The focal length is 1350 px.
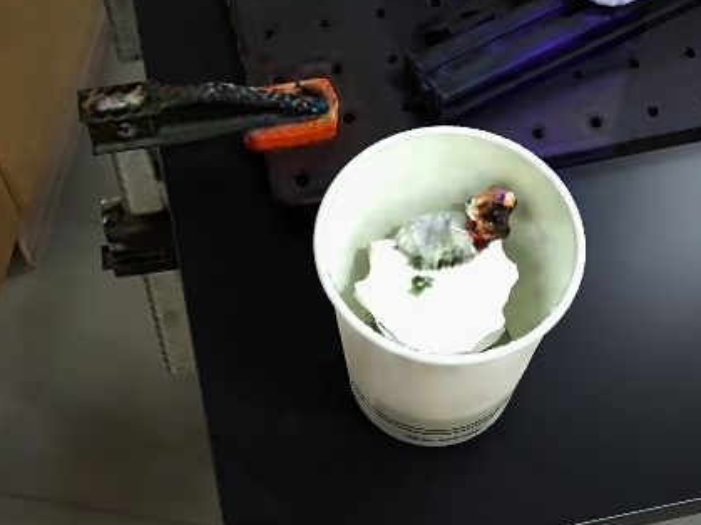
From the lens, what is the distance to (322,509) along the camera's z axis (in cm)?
50.9

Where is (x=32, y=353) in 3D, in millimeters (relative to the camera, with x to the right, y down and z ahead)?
(-319, 91, 1350)

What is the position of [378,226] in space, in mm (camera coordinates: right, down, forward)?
(10, -13, 494)

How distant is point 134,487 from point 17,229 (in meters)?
0.270

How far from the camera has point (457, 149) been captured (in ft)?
1.530

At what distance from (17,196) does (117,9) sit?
19.84 inches

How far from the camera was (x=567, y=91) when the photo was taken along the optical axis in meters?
0.582

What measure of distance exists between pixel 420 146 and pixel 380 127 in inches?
4.39

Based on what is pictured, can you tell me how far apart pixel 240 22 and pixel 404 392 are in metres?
0.213

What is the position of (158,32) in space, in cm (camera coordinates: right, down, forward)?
(-8.7, -10.4, 61.3)

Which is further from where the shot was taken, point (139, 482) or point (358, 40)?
point (139, 482)

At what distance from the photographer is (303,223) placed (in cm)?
56.7

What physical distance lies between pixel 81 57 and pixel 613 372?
40.89 inches

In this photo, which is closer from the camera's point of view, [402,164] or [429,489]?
[402,164]

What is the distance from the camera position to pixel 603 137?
1.873 feet

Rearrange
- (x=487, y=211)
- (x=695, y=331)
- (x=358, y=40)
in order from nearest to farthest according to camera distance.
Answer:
(x=487, y=211), (x=695, y=331), (x=358, y=40)

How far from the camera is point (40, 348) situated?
135.3 centimetres

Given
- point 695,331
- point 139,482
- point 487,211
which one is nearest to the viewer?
point 487,211

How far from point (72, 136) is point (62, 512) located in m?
0.419

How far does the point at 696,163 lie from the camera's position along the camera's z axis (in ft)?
1.902

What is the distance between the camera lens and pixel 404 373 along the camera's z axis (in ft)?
1.465

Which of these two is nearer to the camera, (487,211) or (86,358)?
(487,211)

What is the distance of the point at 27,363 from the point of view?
4.414 ft
